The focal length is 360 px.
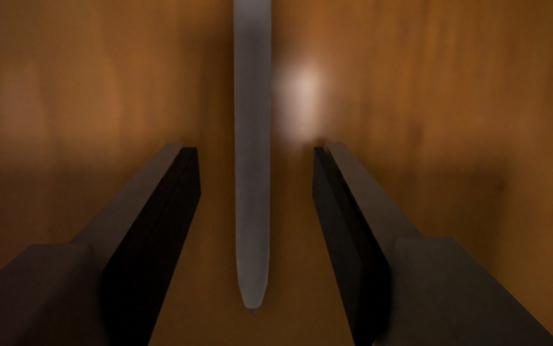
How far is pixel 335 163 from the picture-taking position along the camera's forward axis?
71mm

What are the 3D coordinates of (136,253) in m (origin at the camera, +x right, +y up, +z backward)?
(-0.017, -0.010, -0.043)

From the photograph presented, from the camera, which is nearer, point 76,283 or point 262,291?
point 76,283

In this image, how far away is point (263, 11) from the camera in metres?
0.082

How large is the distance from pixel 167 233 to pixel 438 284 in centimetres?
3.9

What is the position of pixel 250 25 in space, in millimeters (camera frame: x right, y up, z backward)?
(-6, 34, -82)

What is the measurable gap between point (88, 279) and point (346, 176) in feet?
0.143

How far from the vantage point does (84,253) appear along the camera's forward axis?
0.036 metres

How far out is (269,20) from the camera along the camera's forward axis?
0.278 ft

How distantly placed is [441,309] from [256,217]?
2.54 inches

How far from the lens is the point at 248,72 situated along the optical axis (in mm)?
84

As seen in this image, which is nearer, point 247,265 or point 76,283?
point 76,283

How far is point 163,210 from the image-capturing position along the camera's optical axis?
0.053 metres

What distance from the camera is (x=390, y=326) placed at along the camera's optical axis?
1.59 inches

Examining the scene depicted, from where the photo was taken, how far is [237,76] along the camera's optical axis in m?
0.085

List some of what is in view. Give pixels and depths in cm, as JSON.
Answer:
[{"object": "grey pen", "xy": [254, 138], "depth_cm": 8.7}]

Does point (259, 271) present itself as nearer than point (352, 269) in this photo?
No
